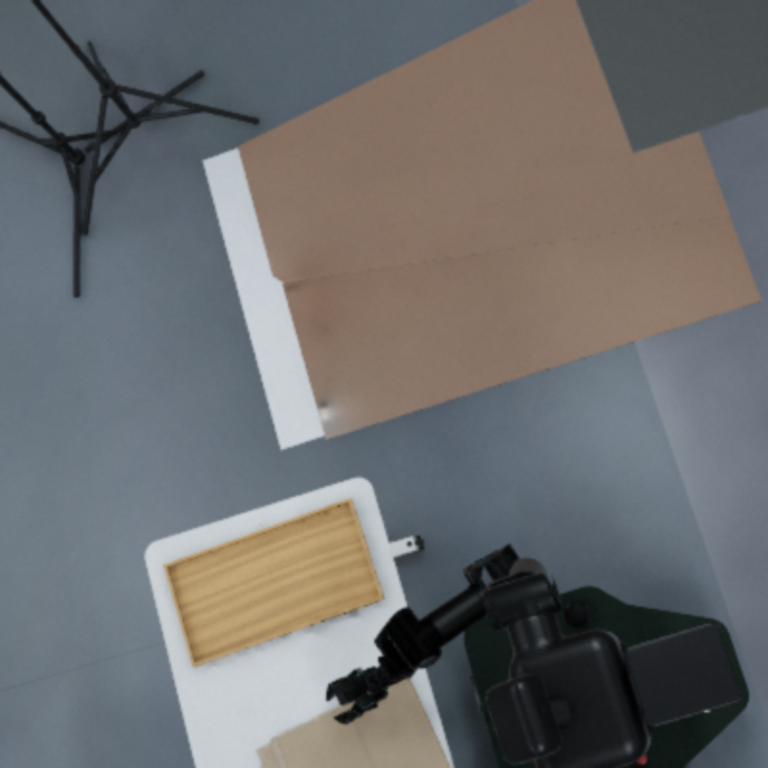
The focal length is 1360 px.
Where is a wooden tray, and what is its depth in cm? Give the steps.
Location: (221, 594)
Endpoints: (182, 614), (364, 549)
Size in the image = √((364 - 182)² + (614 - 549)²) = 193 px
True size ≈ 47.2 cm
Distance from the camera = focal length · true size / size in the image = 1360 · 47.2 / 193 = 332.6 cm
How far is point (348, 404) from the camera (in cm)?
419.8
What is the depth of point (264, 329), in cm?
428.9
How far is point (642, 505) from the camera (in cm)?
402.1
